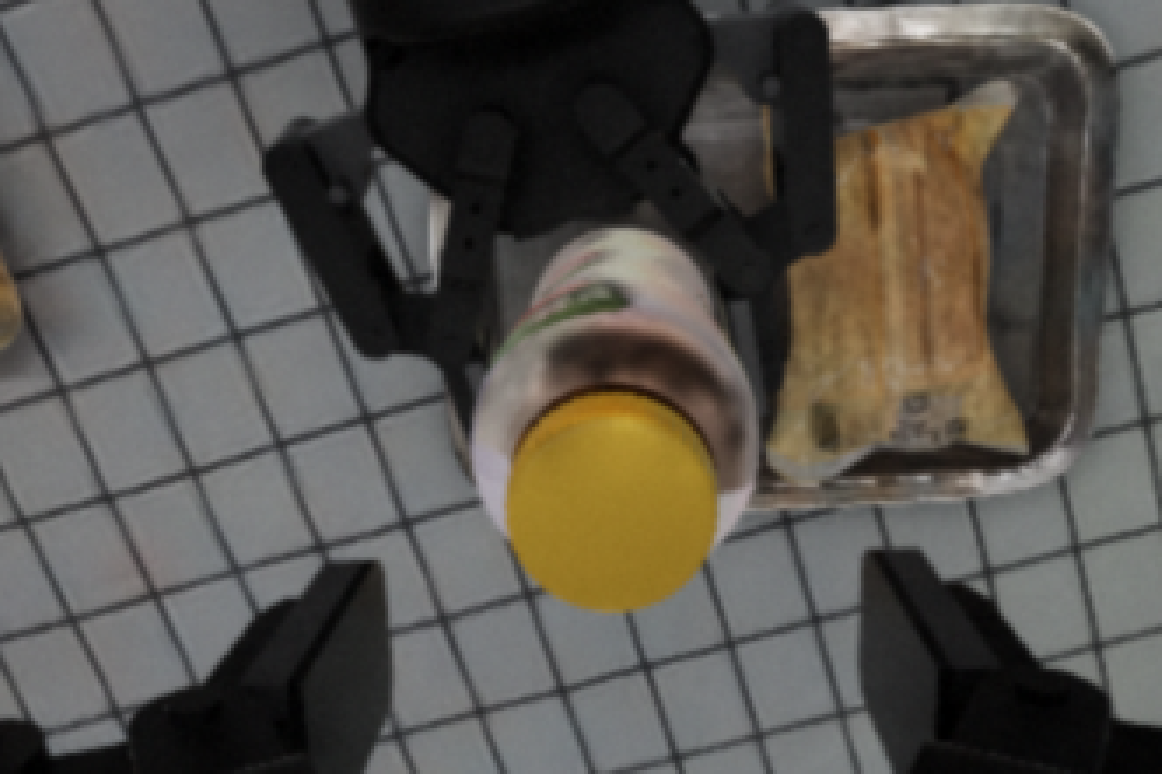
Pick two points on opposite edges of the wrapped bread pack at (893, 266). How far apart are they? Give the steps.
True size: about 12.4 cm
Opposite edges: (891, 122), (897, 447)
Size in the image = sqrt((897 - 891)^2 + (447 - 122)^2) = 325 px
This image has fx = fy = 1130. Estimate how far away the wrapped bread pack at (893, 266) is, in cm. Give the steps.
Depth = focal length * true size / size in the image = 1130 * 12.4 / 325 = 43.1 cm
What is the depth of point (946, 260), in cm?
41.3
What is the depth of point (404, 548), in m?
0.479
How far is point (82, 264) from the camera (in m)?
0.447
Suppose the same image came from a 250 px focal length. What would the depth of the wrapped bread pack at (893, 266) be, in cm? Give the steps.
Depth = focal length * true size / size in the image = 250 * 12.4 / 325 = 9.5 cm
